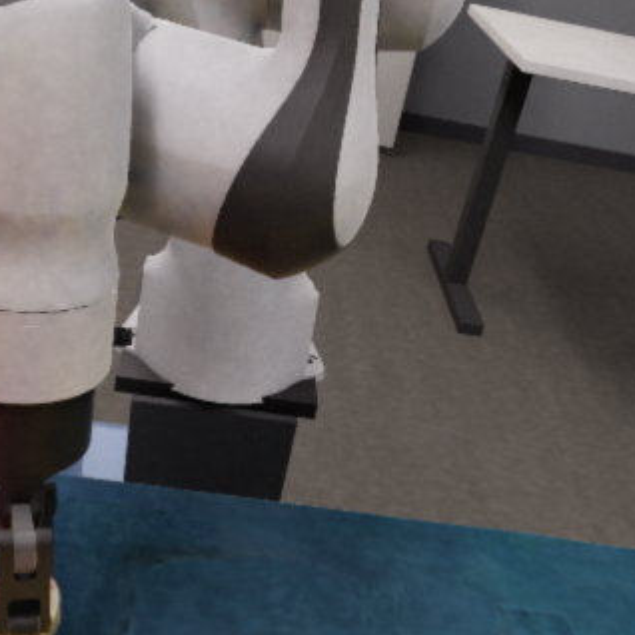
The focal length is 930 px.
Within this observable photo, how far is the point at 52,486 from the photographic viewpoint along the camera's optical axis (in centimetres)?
46.9

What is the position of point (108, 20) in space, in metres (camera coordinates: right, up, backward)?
(-0.078, 0.109, -0.368)

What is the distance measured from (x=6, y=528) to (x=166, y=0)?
15.30 inches

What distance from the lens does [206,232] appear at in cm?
44.6

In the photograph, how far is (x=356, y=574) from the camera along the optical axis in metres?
0.624

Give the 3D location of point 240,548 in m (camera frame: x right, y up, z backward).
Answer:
(-0.053, -0.159, -0.624)

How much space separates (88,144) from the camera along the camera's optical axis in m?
0.374

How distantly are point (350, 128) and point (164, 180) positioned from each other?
0.086 metres

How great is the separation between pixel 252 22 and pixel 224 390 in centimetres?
27.7

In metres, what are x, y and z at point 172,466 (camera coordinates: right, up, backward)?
(-0.126, -0.131, -0.797)

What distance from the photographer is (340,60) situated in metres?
0.417

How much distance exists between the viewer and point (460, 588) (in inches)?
24.89

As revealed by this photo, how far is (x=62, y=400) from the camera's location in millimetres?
427

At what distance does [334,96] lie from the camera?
1.370 ft

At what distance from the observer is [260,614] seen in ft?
1.874
